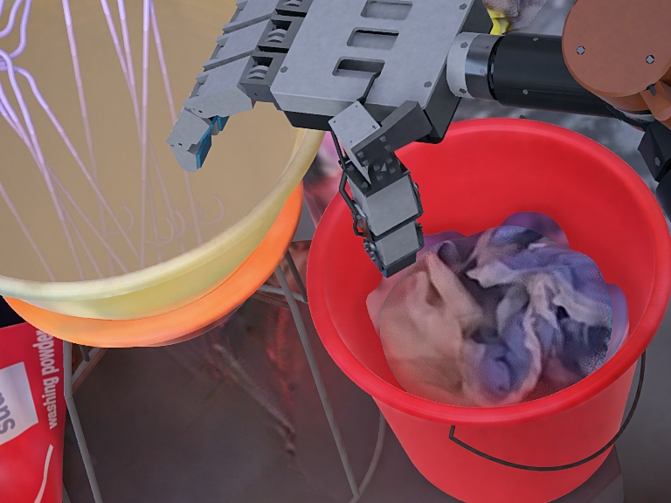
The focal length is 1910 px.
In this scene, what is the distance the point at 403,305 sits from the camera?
185.1cm

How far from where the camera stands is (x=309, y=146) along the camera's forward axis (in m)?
1.50

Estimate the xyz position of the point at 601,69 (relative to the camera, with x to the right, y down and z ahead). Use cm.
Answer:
(14.3, -9.8, 102.8)

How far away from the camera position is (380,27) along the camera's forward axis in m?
1.22

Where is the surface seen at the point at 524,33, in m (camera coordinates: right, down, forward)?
(0.116, -0.134, 1.176)

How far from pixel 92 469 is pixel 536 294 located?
0.45 metres

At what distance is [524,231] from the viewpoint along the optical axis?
189.5 centimetres

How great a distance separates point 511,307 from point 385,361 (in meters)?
0.17

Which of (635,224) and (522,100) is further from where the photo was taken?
(635,224)

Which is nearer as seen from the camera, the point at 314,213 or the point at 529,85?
the point at 529,85

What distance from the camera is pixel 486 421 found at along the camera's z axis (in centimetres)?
166.7

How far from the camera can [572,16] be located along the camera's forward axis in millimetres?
1041

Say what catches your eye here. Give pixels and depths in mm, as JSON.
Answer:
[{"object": "light purple hanger", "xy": [10, 75], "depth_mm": 1591}]

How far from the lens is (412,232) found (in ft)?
4.11

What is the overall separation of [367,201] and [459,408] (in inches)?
20.10

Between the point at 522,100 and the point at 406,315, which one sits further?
the point at 406,315

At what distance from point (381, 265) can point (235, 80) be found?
156 mm

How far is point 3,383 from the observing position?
2.00m
